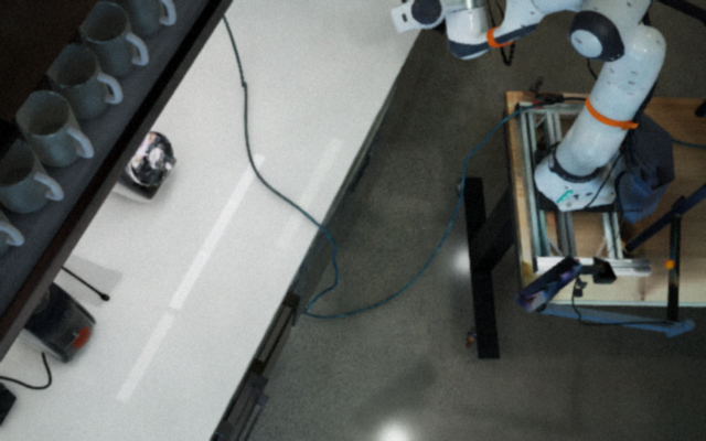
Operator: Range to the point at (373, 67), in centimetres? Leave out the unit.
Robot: 219
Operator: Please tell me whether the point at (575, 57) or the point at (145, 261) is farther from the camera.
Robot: point at (575, 57)
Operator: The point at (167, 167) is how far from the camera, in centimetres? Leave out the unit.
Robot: 189
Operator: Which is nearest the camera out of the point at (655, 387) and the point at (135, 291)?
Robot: point at (135, 291)
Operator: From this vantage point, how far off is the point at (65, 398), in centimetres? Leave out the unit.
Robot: 180
